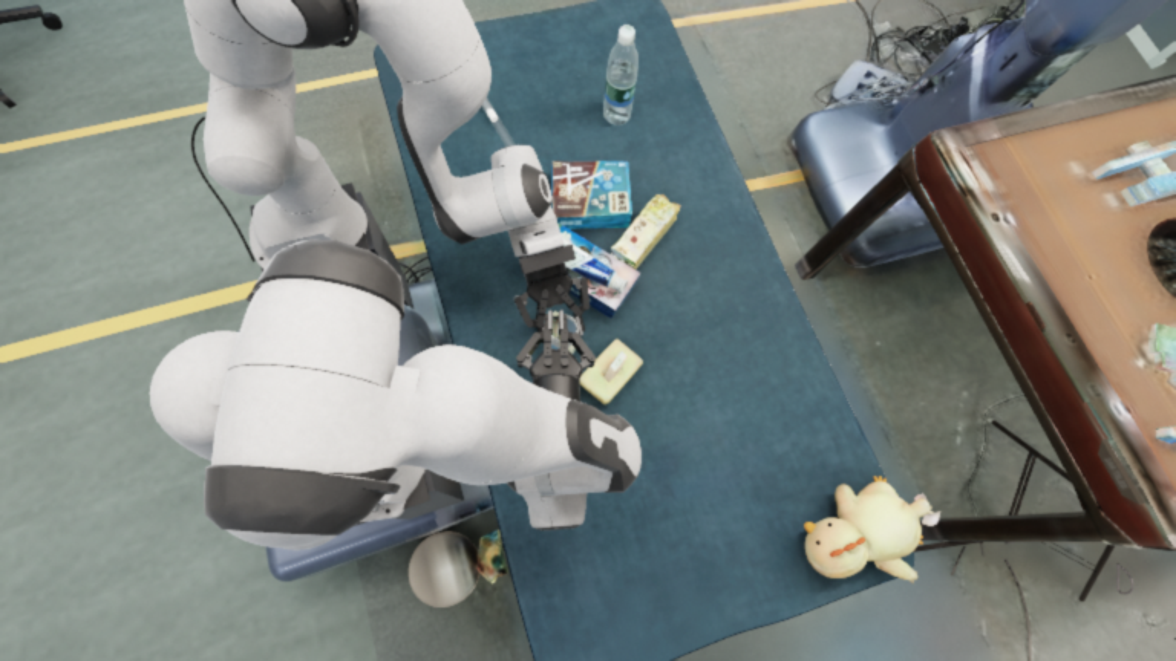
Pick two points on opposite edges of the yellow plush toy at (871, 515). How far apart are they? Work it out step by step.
Physical span ≈ 15.6 cm
Edge pixels: (869, 561), (874, 475)
Span in the image = sqrt((874 - 869)^2 + (561 - 475)^2) = 86 px
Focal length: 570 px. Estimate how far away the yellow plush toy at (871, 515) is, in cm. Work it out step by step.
Depth = focal length * physical span / span in the image = 570 * 15.6 / 86 = 103.4 cm
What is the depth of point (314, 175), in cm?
94.5
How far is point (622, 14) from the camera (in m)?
1.411
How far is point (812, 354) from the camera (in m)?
1.156
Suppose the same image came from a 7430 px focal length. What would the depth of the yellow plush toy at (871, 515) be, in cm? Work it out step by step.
Depth = focal length * physical span / span in the image = 7430 * 15.6 / 86 = 1347.8 cm
